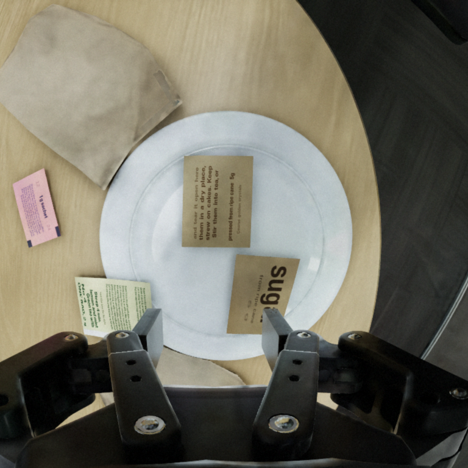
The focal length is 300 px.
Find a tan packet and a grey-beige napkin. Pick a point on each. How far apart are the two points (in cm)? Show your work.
Tan packet: pixel (225, 205), depth ≈ 19.4 cm
Grey-beige napkin: pixel (95, 95), depth ≈ 18.9 cm
Gap across the image ≈ 12.2 cm
Depth gap = 19.4 - 18.9 = 0.5 cm
Total distance = sqrt(gap across the image^2 + depth gap^2) = sqrt(12.2^2 + 0.5^2) = 12.2 cm
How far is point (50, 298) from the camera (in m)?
0.222
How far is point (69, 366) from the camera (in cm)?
9.0
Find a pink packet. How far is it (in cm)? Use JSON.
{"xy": [35, 219], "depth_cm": 20.6}
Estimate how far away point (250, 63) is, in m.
0.191
